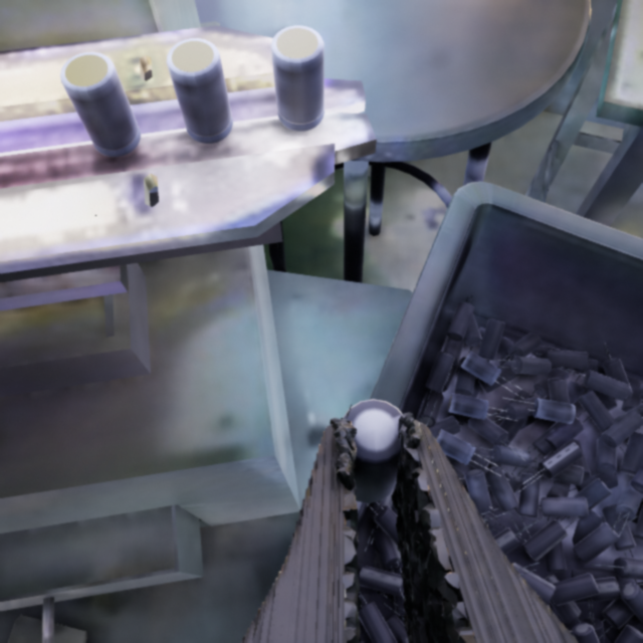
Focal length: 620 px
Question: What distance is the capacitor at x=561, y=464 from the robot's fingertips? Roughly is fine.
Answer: Roughly 33 centimeters

